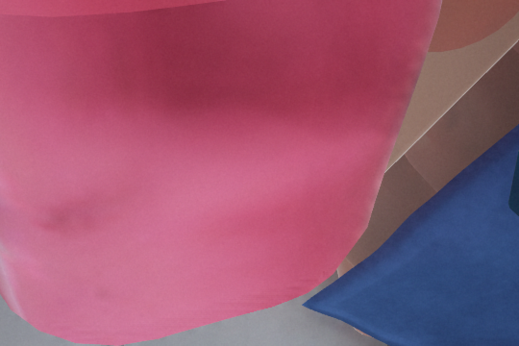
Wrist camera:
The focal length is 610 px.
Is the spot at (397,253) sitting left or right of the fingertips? Hmm, right.
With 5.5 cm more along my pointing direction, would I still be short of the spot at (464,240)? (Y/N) Y.
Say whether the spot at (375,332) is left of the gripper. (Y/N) N.
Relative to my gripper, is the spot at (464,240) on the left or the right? Pretty sure it's right.
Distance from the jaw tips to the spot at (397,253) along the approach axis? Something like 8.8 cm.
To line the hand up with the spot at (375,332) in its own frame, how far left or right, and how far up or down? Go 6.9 cm to the right and 11.8 cm down.
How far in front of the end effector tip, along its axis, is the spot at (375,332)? It's 11.4 cm.
